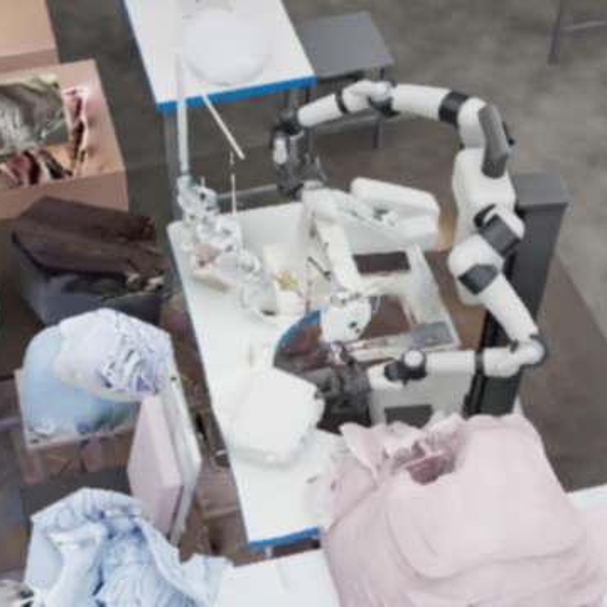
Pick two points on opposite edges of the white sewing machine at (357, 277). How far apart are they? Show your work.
Actual size ≈ 47.8 cm
Opposite edges: (343, 192), (371, 358)
Size in the image = √((371 - 343)² + (358 - 192)²) = 168 px
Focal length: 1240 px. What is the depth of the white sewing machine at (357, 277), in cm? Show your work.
Depth = focal length · actual size / size in the image = 1240 · 47.8 / 168 = 352.8 cm
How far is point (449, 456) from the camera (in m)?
2.902
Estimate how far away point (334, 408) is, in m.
3.208
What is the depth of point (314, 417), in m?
3.162
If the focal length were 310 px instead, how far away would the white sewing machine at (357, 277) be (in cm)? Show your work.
Depth = focal length · actual size / size in the image = 310 · 47.8 / 168 = 88.2 cm
